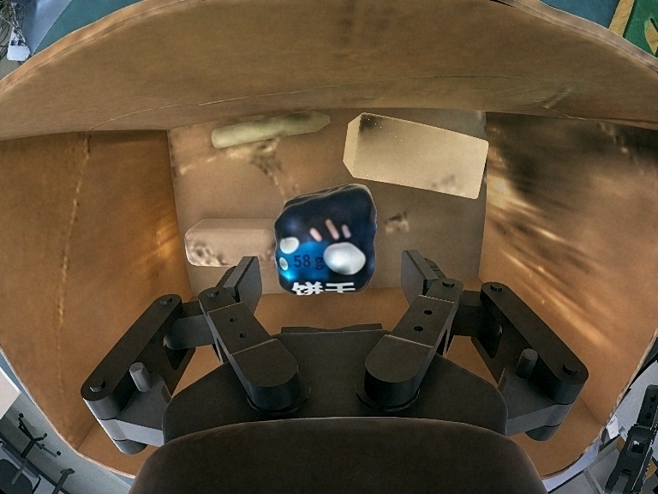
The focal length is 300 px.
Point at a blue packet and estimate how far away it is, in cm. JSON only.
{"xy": [341, 262], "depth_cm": 16.1}
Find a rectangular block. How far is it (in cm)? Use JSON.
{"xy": [441, 155], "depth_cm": 11.2}
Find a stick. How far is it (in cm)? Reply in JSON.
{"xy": [222, 134], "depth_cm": 16.5}
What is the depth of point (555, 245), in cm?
12.3
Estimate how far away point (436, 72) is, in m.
0.072
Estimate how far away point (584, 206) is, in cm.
10.1
